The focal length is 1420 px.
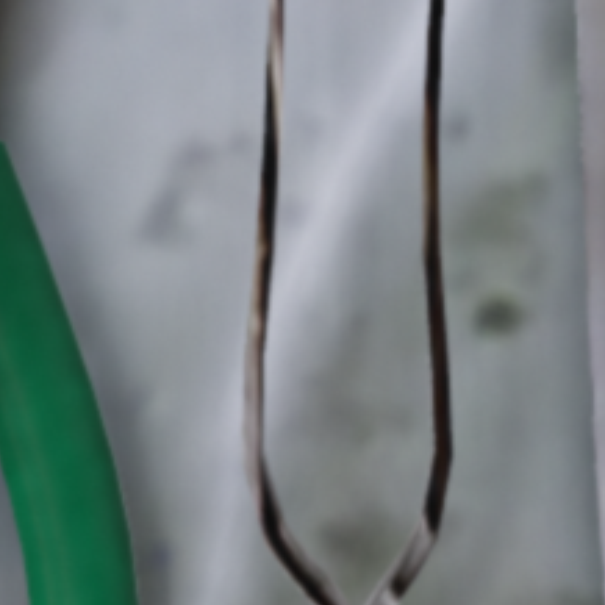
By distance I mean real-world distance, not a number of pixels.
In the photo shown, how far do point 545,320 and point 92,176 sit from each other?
5.4cm

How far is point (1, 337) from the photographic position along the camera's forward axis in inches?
6.03

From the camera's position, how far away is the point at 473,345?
6.54 inches

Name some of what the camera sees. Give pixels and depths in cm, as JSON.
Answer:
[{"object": "cross lock tweezers", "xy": [273, 525], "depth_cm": 14.1}]

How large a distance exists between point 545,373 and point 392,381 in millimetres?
18

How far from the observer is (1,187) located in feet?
0.502

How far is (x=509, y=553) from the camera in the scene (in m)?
0.169

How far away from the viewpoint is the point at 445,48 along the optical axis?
163 millimetres

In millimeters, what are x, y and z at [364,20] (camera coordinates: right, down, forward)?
(7, -32, 162)

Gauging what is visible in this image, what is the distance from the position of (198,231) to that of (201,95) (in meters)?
0.015

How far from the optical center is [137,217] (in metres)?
0.163

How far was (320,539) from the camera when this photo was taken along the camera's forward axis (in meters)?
0.167

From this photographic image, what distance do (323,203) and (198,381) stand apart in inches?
0.98

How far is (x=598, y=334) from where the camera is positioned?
16.2cm

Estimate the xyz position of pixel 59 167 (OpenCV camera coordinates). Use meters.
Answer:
(-0.027, -0.015, 0.162)
